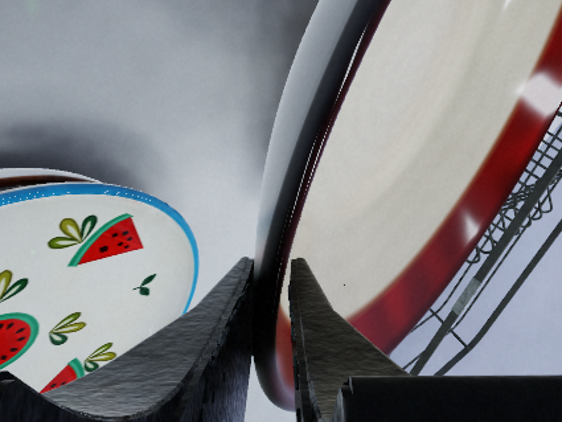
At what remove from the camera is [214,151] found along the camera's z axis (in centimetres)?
35.6

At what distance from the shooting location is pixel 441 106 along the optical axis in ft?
0.782

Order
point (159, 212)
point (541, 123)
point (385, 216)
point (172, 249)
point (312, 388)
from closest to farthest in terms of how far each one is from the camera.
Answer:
point (312, 388), point (385, 216), point (541, 123), point (159, 212), point (172, 249)

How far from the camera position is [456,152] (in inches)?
10.04

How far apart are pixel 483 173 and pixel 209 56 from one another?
13.7cm

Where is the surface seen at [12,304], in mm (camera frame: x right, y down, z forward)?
(-116, 41, 288)

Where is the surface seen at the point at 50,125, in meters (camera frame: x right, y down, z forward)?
(-0.093, -0.035, 0.265)

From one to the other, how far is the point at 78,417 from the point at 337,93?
0.215ft

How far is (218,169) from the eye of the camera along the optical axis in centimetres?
37.0

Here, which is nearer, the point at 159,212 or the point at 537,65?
the point at 537,65

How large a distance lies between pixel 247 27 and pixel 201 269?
0.586 ft

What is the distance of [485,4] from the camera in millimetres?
221

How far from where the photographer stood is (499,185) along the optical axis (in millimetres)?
268

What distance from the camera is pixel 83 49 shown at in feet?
0.829

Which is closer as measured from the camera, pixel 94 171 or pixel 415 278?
pixel 415 278

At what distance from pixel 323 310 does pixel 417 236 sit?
153mm

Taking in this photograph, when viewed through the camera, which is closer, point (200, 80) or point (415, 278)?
point (415, 278)

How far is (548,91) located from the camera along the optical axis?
0.257 meters

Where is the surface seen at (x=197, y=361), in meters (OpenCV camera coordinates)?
(-0.011, 0.020, 0.086)

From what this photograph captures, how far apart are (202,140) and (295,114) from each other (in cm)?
23.9

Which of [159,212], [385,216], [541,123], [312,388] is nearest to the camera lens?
[312,388]

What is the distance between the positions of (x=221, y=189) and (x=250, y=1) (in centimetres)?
12.2

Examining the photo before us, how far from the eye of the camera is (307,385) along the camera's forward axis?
7.8cm
